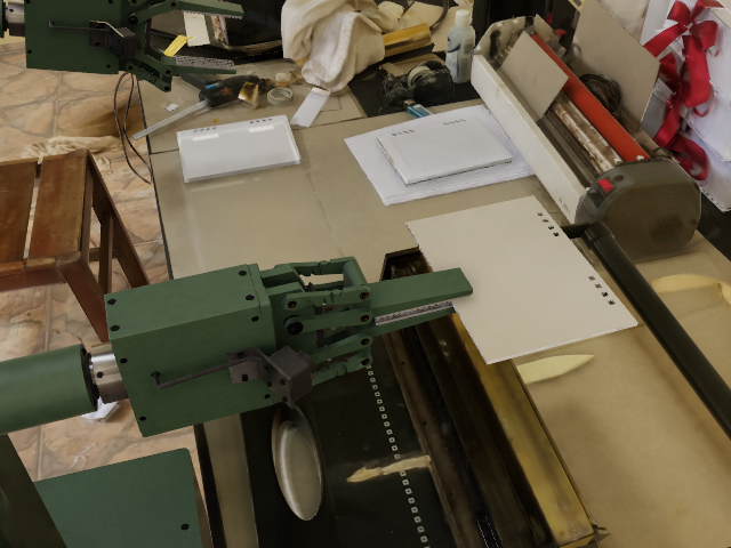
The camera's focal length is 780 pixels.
**In this photo, does the surface at [430, 91] lie less than 500 mm from the point the shot was taken from? (Y/N)**
N

**Distance of the standing cardboard sheet seen at [623, 61] from the lens? Report lengths in mm.**
972

**Guess how far the wooden chair seen at [57, 254] is from the lens. Report lengths in mm.**
1453

**Which one is more distant from the lens: the surface at [208, 179] or the pale yellow pointed strip seen at [564, 362]?**
surface at [208, 179]

**Which is further off, the surface at [443, 228] or the white booklet seen at [434, 144]?**
white booklet seen at [434, 144]

**Is it more than 500 mm from the camera to the surface at [287, 161]? (Y/N)**
Y

**From the camera's viewpoint, is the surface at [573, 368] closer in than the black glue gun seen at [210, 97]? (Y/N)**
Y

